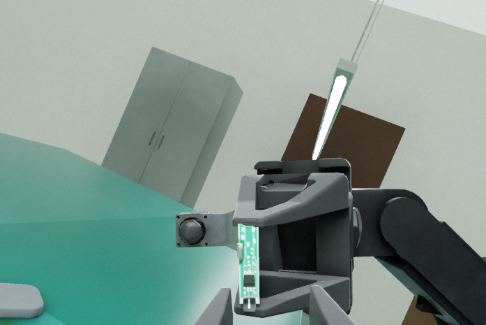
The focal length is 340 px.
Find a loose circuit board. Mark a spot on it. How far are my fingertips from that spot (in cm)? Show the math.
Where the fingertips would meet: at (270, 301), depth ≈ 10.7 cm
Loose circuit board: at (249, 284), depth ≈ 14.3 cm
Ahead = object depth − fingertip depth = 14.3 − 10.7 = 3.6 cm
Right of the fingertips ≈ -0.7 cm
Down from the fingertips ≈ 0.5 cm
Distance = √(ahead² + right² + down²) = √(3.6² + (-0.7)² + 0.5²) = 3.7 cm
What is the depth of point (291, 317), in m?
0.631
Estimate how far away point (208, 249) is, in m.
0.863
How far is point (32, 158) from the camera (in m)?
1.037
